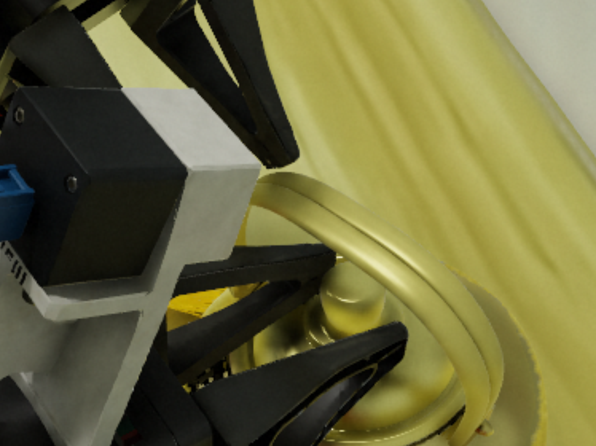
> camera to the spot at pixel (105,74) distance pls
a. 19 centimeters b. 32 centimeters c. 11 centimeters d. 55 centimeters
b
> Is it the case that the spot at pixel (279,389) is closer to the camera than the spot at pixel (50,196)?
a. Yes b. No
b
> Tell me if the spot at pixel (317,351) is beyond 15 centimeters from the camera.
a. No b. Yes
b
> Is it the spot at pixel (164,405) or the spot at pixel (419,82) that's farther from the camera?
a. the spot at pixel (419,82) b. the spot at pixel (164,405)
a
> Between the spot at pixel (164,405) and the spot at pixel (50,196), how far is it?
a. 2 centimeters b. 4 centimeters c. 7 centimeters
c
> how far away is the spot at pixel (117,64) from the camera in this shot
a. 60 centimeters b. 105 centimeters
a
